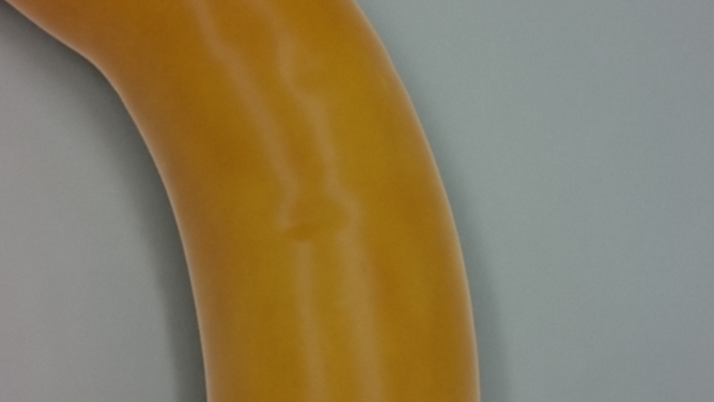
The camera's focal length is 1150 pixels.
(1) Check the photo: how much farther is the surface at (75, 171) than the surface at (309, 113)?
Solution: 3.1 centimetres
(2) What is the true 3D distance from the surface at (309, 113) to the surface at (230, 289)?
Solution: 2.6 centimetres
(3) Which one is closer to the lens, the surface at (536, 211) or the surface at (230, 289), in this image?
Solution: the surface at (230, 289)
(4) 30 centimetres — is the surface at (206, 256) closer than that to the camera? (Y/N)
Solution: Y
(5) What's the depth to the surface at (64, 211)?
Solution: 18.4 centimetres
